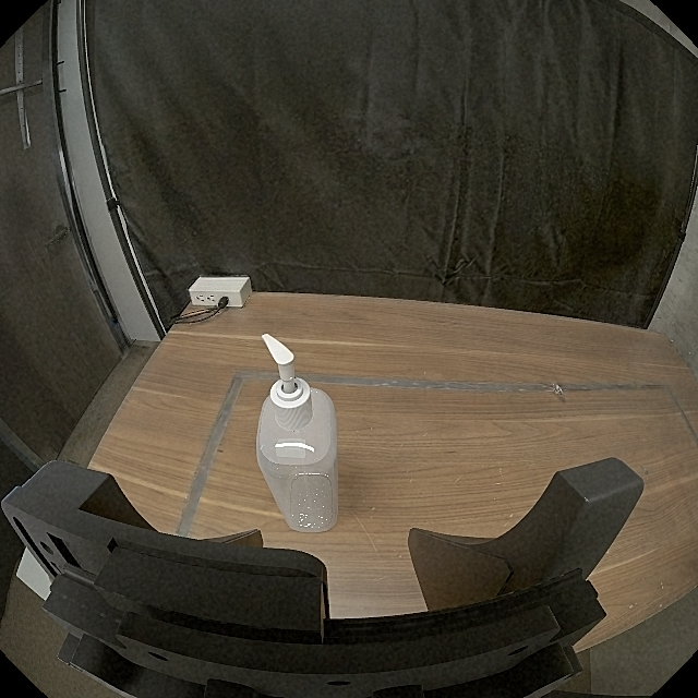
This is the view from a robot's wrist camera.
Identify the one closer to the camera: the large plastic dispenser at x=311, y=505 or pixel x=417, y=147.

The large plastic dispenser at x=311, y=505.

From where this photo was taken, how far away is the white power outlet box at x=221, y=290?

672 mm.

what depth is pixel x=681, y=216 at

499 mm.

